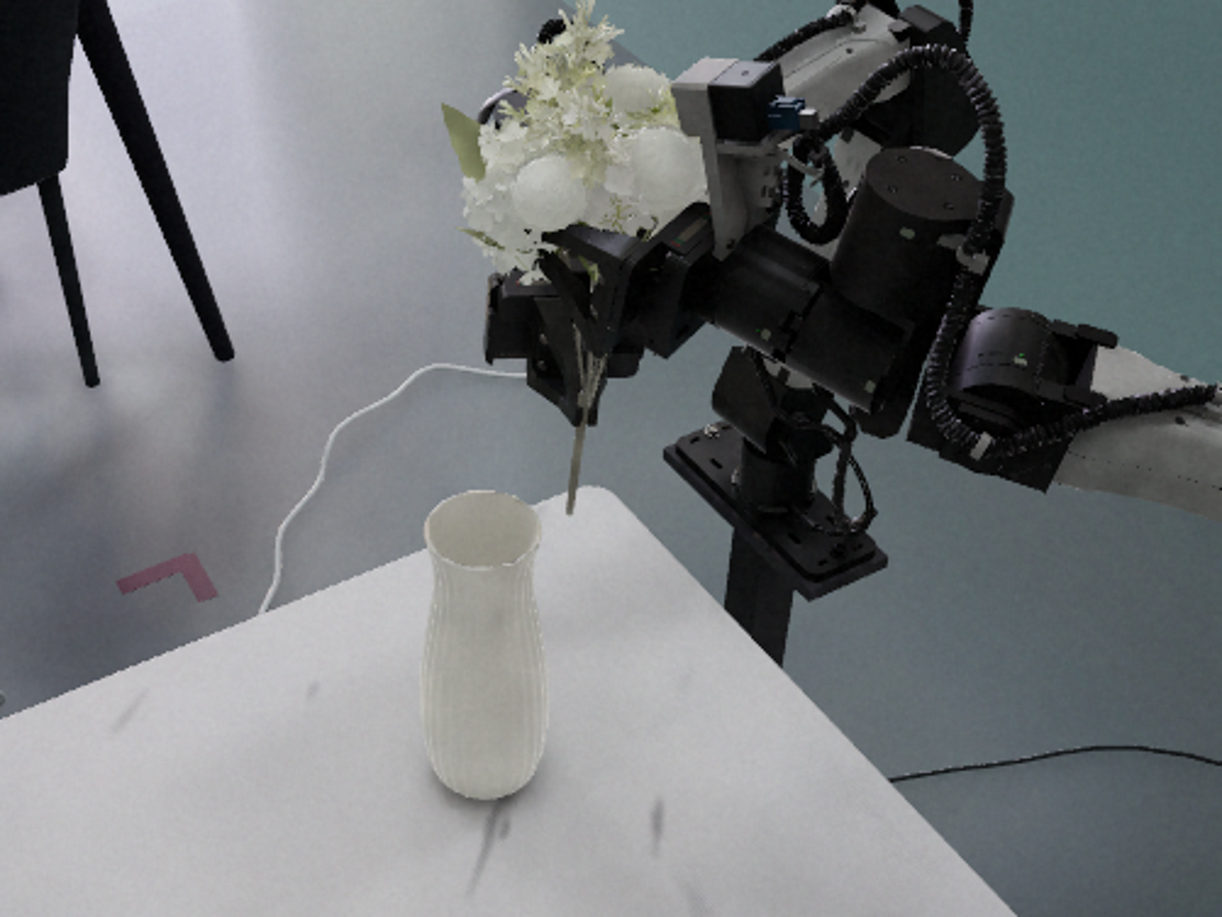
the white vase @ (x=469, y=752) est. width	0.09 meters
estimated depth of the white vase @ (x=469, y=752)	1.28 meters
